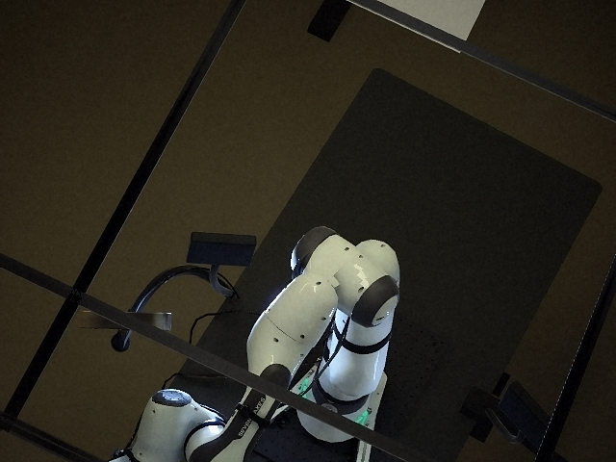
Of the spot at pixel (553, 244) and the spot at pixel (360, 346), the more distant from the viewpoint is the spot at pixel (553, 244).
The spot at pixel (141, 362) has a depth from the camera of 5.8 m.
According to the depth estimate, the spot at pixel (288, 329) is 4.0 m from the camera.
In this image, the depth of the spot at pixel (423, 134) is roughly 5.2 m.
